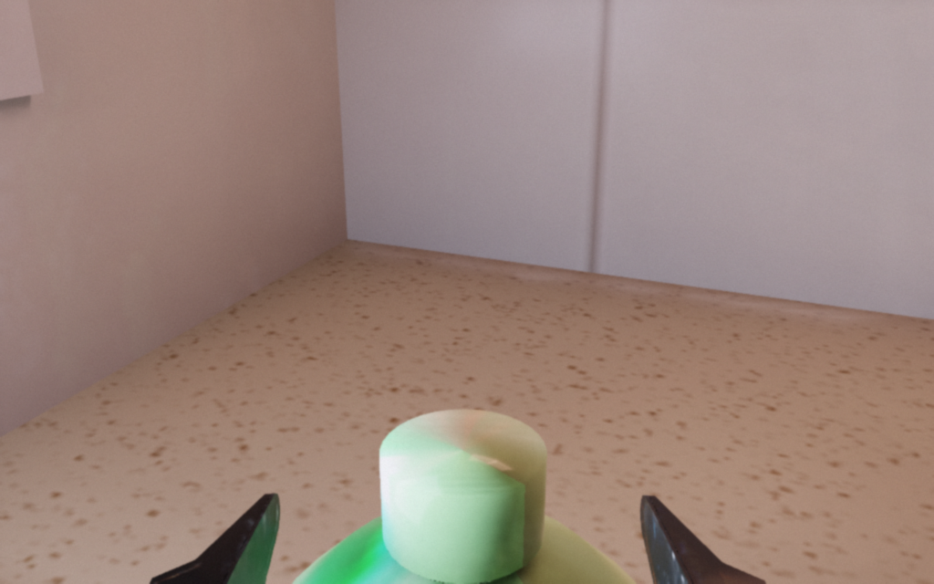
Which way, and how far, should the hand shift sideways to be centered on the spot at (761,547)?
Answer:
Right by 16.9 cm.
Give the distance from the end effector fingertips to the spot at (154,522).
Answer:
39.8 cm.
How far is the spot at (269,578) from my fingertips?
Answer:
33.3 cm.
Along the approach vector, what's the offset from the TCP to the spot at (761,547)?
Answer:
26.0 cm.
Looking at the wrist feed, should the fingers be moved up or down to point at the spot at (761,547)?
Answer:
Down.
